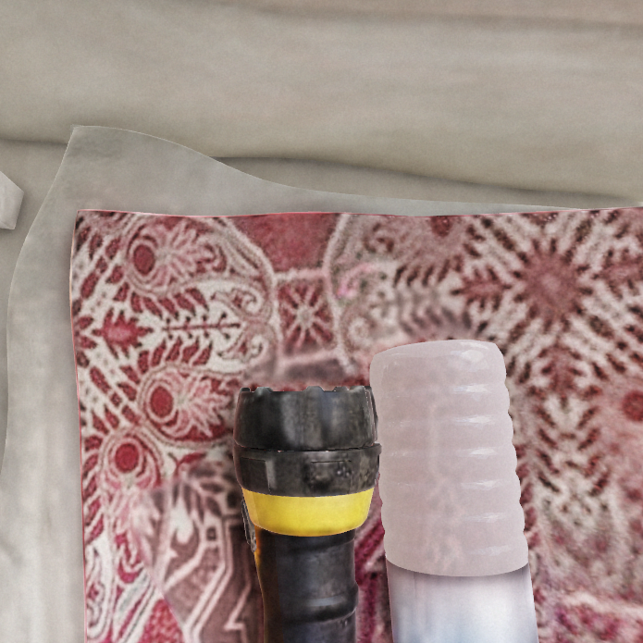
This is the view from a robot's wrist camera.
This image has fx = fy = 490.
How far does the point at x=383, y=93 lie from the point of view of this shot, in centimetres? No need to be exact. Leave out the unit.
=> 28
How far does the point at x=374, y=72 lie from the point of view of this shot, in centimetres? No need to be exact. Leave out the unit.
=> 26
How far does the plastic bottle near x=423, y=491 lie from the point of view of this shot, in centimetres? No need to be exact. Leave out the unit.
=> 20
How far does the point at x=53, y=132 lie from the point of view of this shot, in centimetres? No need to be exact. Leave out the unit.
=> 34
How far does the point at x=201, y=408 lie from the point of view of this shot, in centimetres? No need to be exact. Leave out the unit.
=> 24
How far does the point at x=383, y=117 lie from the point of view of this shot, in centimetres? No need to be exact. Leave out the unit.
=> 30
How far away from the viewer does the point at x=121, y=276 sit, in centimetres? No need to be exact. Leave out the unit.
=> 24
